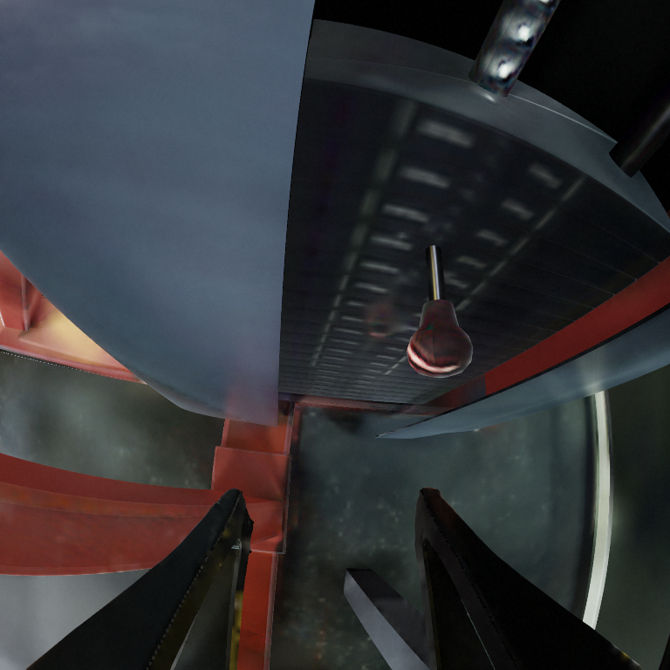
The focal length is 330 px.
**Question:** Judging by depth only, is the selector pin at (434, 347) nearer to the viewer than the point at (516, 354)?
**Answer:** yes

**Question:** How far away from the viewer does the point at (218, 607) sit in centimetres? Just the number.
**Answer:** 6

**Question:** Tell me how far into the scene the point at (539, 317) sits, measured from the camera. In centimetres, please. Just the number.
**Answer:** 21

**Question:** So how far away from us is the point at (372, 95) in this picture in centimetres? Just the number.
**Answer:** 8

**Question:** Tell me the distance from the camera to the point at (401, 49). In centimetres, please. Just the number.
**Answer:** 11

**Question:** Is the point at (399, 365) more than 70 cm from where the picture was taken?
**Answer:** no

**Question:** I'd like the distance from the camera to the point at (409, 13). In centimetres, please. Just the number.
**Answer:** 12

